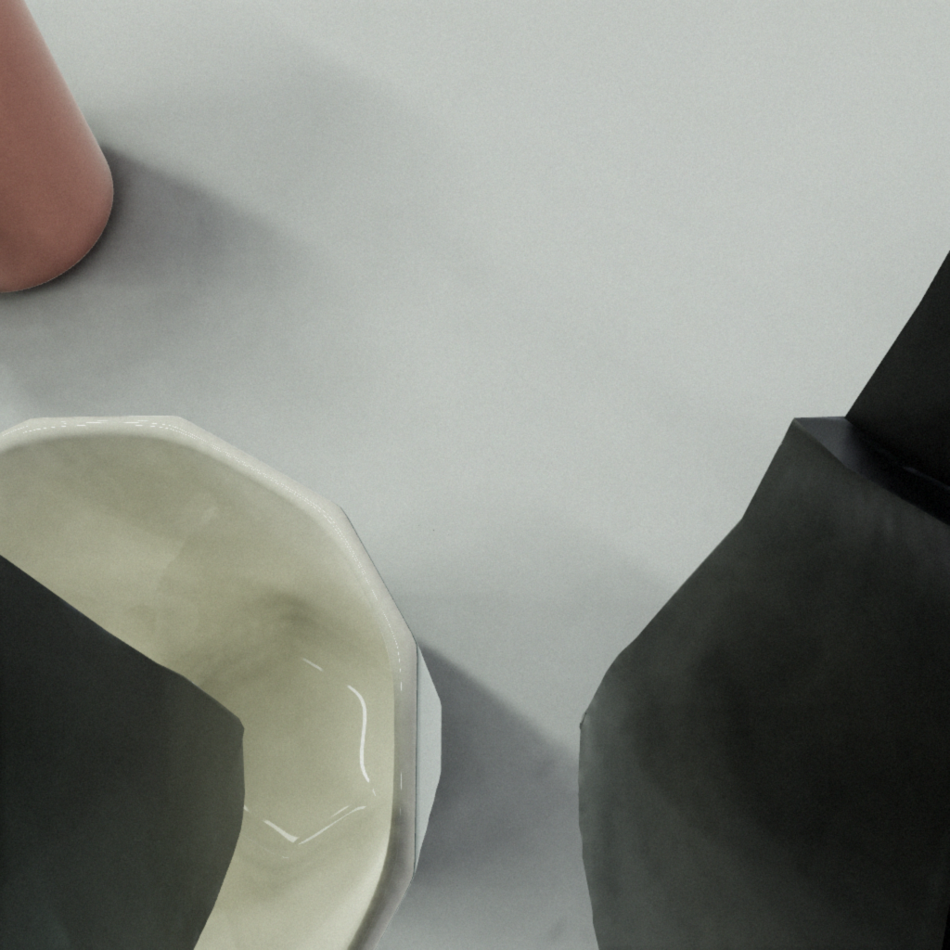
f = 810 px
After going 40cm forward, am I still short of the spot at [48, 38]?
no

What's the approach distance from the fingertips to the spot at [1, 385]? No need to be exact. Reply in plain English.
The approach-axis offset between the TCP and the spot at [1, 385] is 15cm.

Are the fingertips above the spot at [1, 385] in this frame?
No.

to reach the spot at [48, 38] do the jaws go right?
no

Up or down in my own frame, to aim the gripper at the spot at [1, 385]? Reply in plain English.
For pointing at the spot at [1, 385], the required vertical shift in the gripper's own frame is up.

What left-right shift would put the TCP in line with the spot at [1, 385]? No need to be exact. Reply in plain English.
In the left-right direction, the spot at [1, 385] is displaced from the claw by 13cm left.

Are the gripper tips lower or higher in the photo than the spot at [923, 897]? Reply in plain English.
The gripper tips are higher in the photo.

